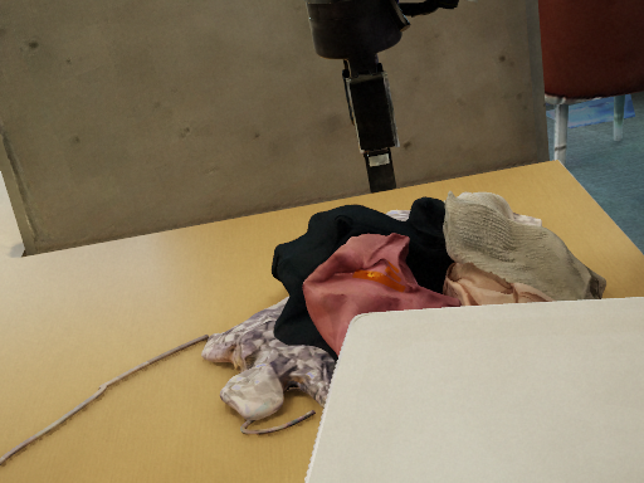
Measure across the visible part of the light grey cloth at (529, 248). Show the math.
True size ~ 16.6 cm
Edges: (445, 216), (602, 276)
Size in the image = sqrt((602 - 445)**2 + (276 - 216)**2) = 168 px
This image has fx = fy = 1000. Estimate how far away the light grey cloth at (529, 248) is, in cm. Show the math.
Distance from the camera = focal length * true size / size in the image = 1000 * 16.6 / 168 = 98.8 cm
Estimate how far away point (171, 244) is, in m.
1.366
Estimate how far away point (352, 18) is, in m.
0.793
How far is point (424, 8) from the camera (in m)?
0.805
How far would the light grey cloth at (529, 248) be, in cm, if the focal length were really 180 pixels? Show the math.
Distance from the camera = focal length * true size / size in the image = 180 * 16.6 / 168 = 17.8 cm
